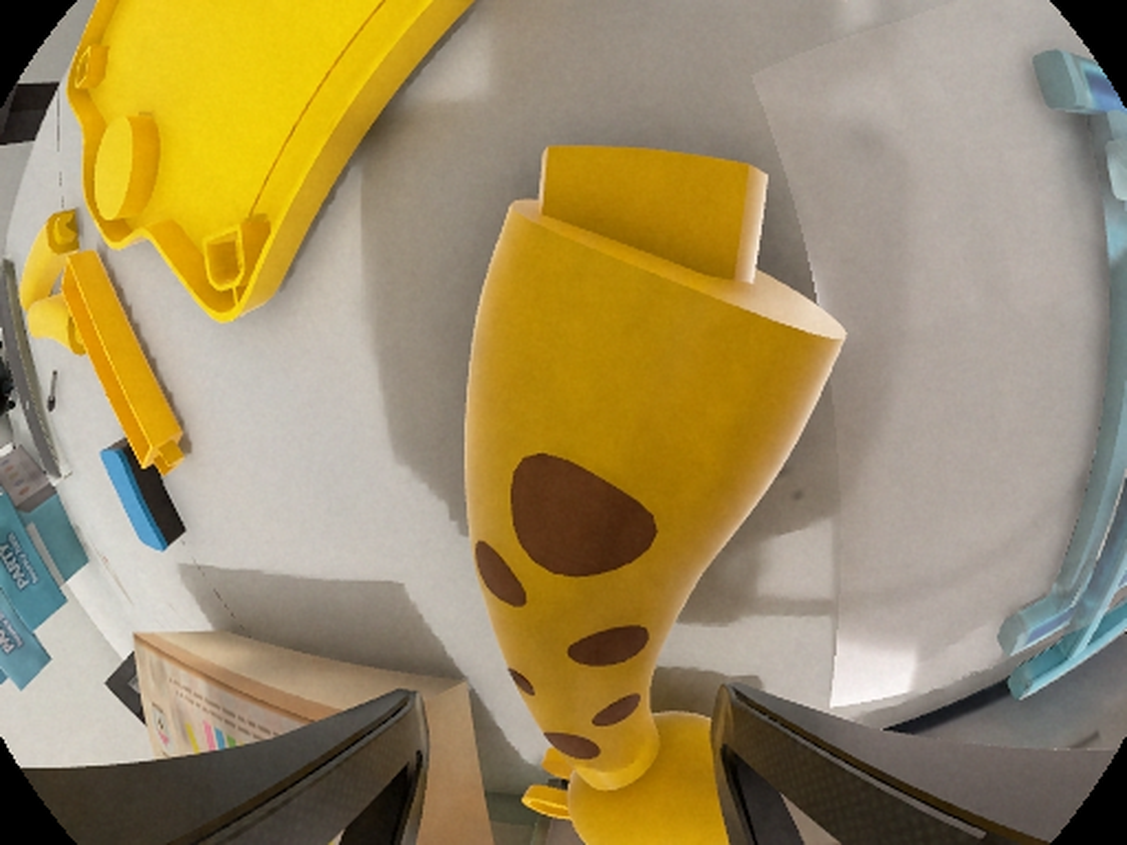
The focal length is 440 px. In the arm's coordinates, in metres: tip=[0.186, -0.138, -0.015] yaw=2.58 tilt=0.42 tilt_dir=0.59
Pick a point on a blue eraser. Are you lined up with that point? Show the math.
Blue eraser: at (150, 516)
Where the gripper would land: (581, 700)
Offset right in the image ≈ -0.185 m
Offset up in the image ≈ -0.011 m (as if seen from straight overhead; perspective puts the point's pixel above the landing spot)
Image right, in the arm's axes = (cos(yaw), sin(yaw)) = (cos(2.58), sin(2.58)) = (-0.846, 0.533)
Image up, in the arm's axes = (-sin(yaw), cos(yaw)) = (-0.533, -0.846)
Move = offset right · image right + offset up · image up = -0.185 · (-0.846, 0.533) + (-0.011) · (-0.533, -0.846) = (0.162, -0.089) m
Target = tip + move = (0.186, -0.138) + (0.162, -0.089) = (0.348, -0.227) m
Distance to move = √(0.162² + (-0.089)²) = 0.185 m
Lined up (within 0.02 m)? 0.185 ≥ 0.02, so no
